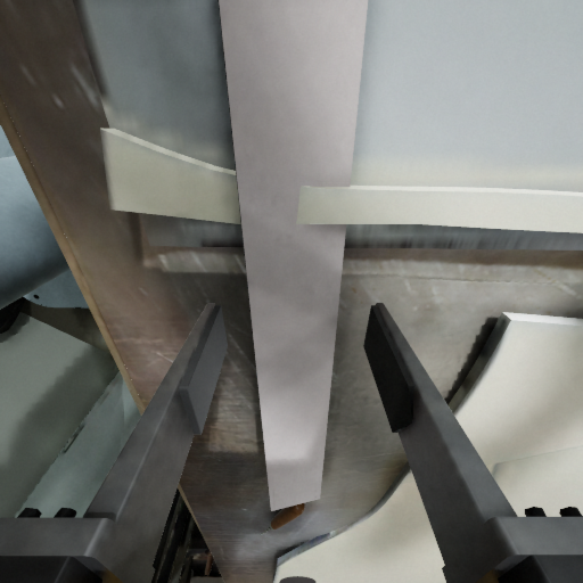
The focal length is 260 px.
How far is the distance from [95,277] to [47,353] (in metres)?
1.234

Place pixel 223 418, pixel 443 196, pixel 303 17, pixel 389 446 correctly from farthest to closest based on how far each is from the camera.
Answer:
pixel 389 446 > pixel 223 418 > pixel 443 196 > pixel 303 17

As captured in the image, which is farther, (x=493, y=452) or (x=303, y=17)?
(x=493, y=452)

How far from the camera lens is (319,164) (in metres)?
0.104

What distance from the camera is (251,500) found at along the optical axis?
12.44 inches

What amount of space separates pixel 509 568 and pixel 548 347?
0.559 feet

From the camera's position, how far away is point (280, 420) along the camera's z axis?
17.9cm

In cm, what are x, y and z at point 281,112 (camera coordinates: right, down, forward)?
(-0.3, -6.3, 9.3)

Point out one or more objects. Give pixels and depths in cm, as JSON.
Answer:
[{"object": "long flat strip", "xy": [287, 128], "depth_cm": 9.6}, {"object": "brown marking awl", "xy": [287, 515], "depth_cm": 30.5}]

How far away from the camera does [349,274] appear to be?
0.160m

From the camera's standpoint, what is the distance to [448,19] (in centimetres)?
9.0

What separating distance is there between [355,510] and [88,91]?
454mm

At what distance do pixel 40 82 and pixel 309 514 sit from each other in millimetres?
454

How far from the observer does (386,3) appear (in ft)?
0.288

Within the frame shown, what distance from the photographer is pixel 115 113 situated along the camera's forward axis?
103 mm

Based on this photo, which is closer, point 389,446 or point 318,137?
point 318,137

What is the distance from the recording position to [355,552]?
39.4 cm

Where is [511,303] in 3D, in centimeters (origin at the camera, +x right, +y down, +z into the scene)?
(14.3, 0.8, 17.1)
